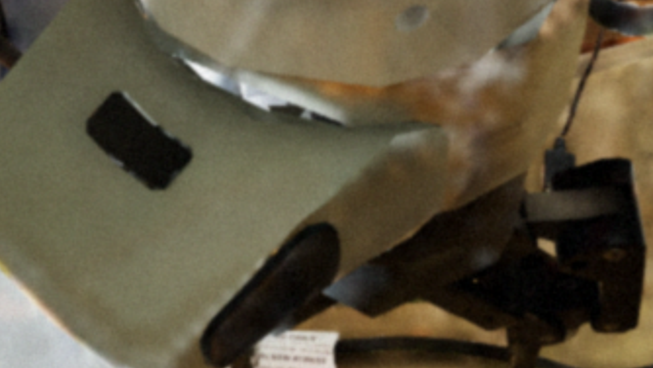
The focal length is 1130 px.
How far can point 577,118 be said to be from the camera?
1.765 feet

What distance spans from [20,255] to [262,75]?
0.05 meters

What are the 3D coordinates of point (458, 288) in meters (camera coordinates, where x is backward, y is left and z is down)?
(-0.304, -0.036, 0.028)

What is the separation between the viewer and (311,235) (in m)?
0.19

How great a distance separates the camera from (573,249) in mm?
295

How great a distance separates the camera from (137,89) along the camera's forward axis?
7.95 inches

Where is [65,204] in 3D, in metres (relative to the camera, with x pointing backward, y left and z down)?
(-0.198, 0.045, 0.004)

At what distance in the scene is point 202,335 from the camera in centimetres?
19.1

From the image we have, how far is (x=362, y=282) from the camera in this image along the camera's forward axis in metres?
0.26

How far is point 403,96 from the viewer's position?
185 mm

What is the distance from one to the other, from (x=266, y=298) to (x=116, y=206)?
0.099 ft

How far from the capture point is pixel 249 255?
18.7cm

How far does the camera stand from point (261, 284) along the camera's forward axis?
0.19 meters

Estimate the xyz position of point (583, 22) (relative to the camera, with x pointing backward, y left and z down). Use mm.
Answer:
(-207, -48, -30)
